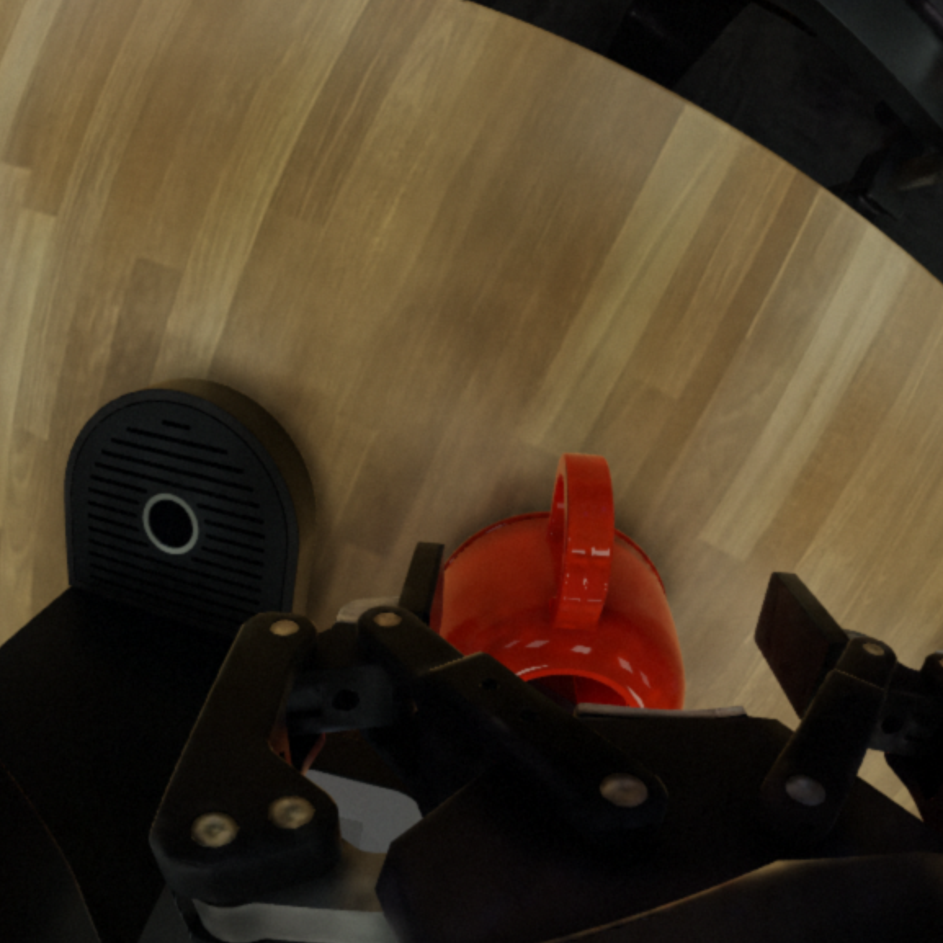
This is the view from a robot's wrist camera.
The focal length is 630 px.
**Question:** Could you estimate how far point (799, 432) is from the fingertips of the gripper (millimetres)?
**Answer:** About 143 millimetres straight-line.

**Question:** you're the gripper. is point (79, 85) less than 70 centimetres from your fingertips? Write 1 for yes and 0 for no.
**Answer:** 1

